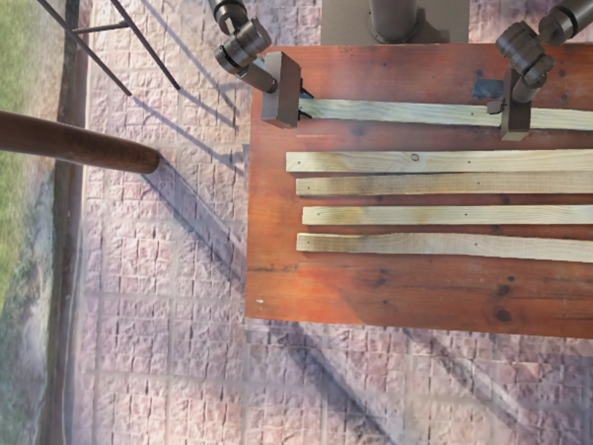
(1) Would you say the wooden plank located at (446, 115) sits under 0.6 m away from the camera?
Solution: No
(2) what is distance of the brown wooden pole located at (28, 132) to the camera
A rough figure will do.
Solution: 1.3 m
(3) how much farther is the surface at (191, 115) compared to the surface at (381, 165)
A rough figure will do.
Solution: 1.0 m
(4) So how far away from us is the surface at (199, 260) in this picture? A rough figure will do.
Solution: 1.9 m
(5) How far is the surface at (53, 181) from me, looking through this camera? A rough figure will do.
Solution: 2.0 m
(6) How far back from the lens is the surface at (151, 313)? A rough figure will do.
Solution: 2.0 m
